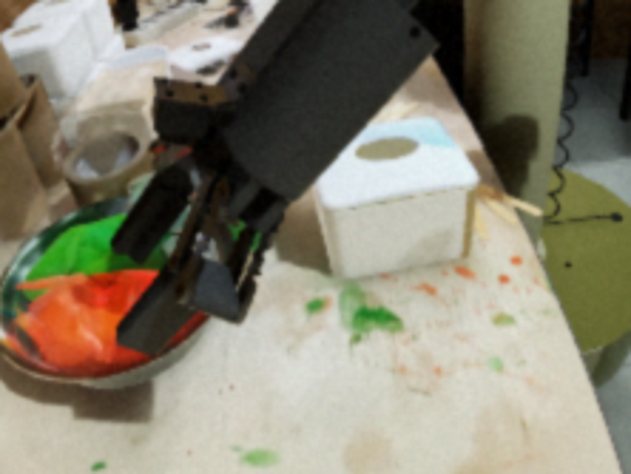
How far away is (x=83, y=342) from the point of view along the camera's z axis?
1.231 ft

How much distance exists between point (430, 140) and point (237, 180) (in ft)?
0.917

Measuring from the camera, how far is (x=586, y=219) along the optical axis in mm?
1080

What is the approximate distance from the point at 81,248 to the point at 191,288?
274mm

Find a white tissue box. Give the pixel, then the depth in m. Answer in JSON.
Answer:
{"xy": [362, 234], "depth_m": 0.450}

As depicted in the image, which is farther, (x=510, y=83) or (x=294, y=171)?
(x=510, y=83)

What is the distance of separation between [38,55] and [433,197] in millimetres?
513

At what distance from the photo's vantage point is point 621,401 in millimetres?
1131

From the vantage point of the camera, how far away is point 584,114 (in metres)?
2.058

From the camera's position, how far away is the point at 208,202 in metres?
0.248

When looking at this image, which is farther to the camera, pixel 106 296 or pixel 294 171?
pixel 106 296

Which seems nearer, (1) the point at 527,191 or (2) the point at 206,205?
(2) the point at 206,205

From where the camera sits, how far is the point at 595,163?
1.811 m

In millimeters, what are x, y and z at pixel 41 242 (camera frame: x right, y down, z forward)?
(-254, 7, 479)

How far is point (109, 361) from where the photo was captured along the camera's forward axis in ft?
1.244

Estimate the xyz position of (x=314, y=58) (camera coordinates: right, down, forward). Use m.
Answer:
(0.000, -0.071, 0.217)

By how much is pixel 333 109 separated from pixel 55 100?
0.583 metres

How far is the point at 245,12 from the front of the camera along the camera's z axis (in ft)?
3.415
